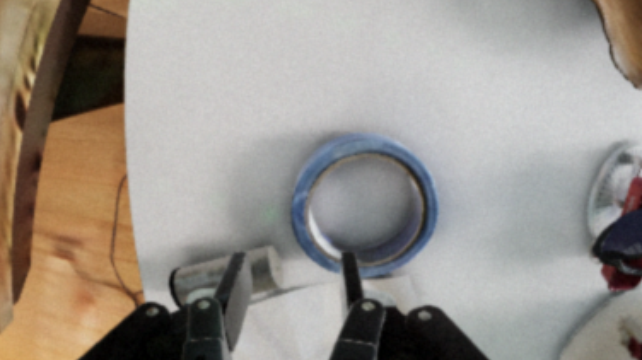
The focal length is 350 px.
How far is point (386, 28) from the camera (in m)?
0.201
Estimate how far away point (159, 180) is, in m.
0.242
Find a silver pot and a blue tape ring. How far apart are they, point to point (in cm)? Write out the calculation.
Silver pot: at (618, 352), depth ≈ 23.4 cm
Blue tape ring: at (396, 249), depth ≈ 23.8 cm
Difference across the image ≈ 25.8 cm
Depth difference = 23.8 - 23.4 = 0.4 cm
Distance = √(difference across the image² + depth difference²) = √(25.8² + 0.4²) = 25.8 cm
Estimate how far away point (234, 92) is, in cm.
21.8
